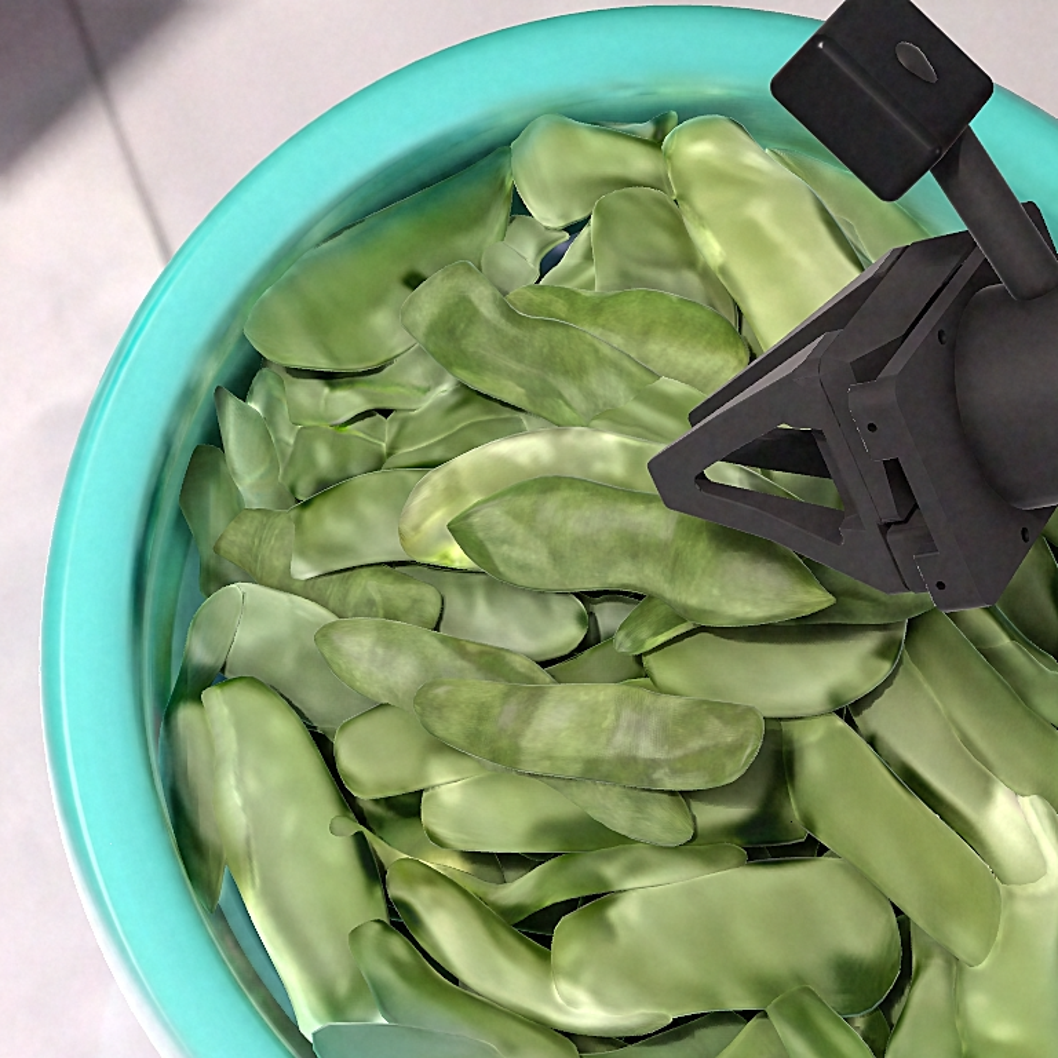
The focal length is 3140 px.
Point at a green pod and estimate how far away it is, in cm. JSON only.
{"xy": [543, 728], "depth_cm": 87.8}
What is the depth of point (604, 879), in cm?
88.4
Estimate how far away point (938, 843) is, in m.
0.92
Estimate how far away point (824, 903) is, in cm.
90.4
